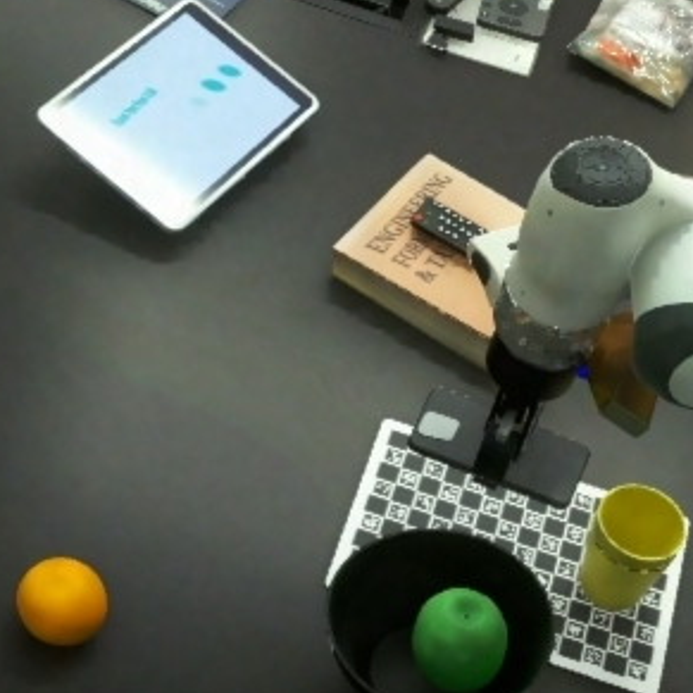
Prompt: Work out which of point [79, 408] and point [472, 60] is closer to the camera. Reply in plain English.
Response: The closer one is point [79, 408].

Prompt: Distance between point [472, 60] and the tablet seen at [160, 115] please
(in m) Round it. Reply in plain English.
Response: Estimated: 0.4 metres.

Prompt: is the camera less than 3 metres away from the tablet seen at [160, 115]
Response: Yes.

